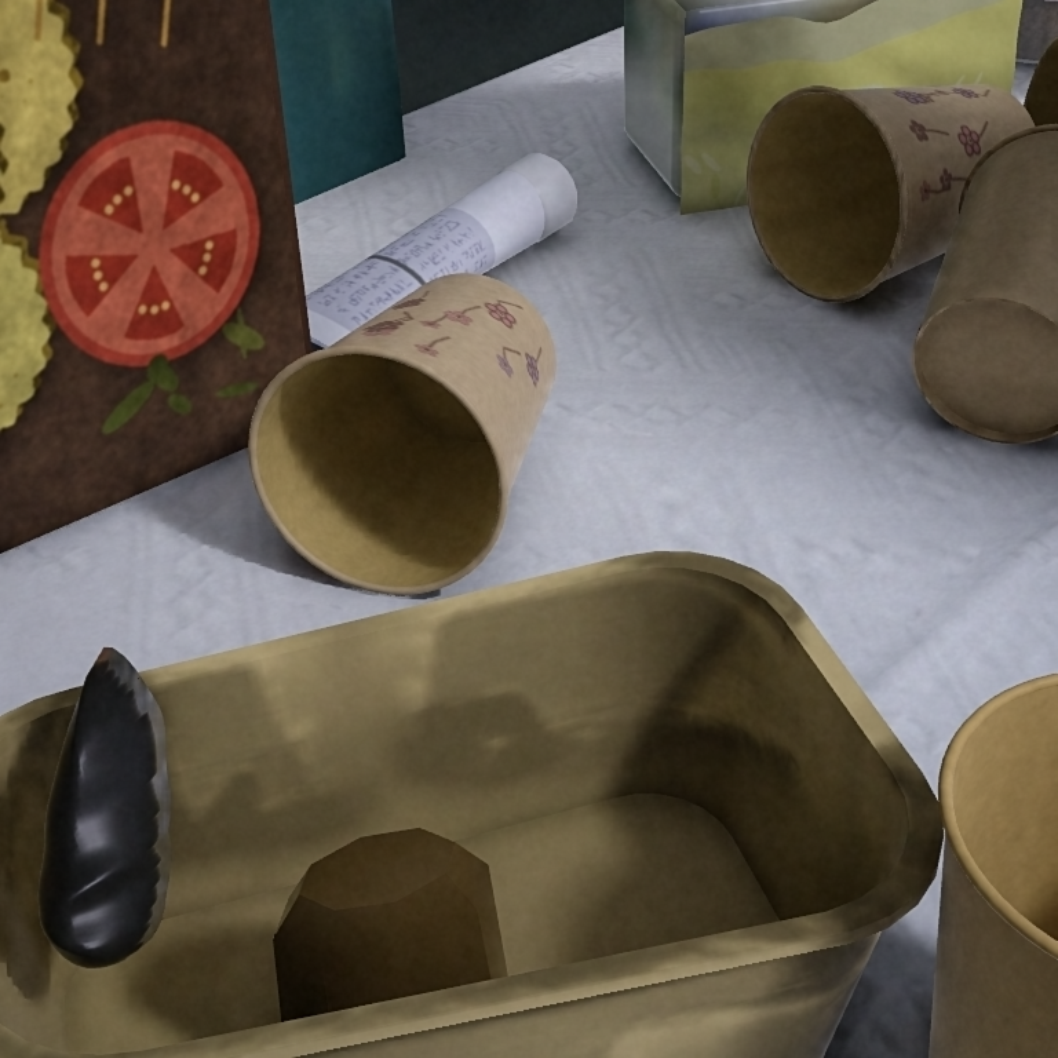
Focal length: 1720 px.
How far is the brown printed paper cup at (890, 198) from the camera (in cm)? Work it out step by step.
Actual size ≈ 6.2 cm
Endpoints: (889, 88), (891, 276)
Size in pixels = √((891 - 889)² + (276 - 88)²) = 188 px
Distance = focal length × actual size / size in pixels = 1720 × 6.2 / 188 = 56.7 cm
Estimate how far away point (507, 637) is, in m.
0.364
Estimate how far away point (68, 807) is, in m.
0.301
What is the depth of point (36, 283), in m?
0.450
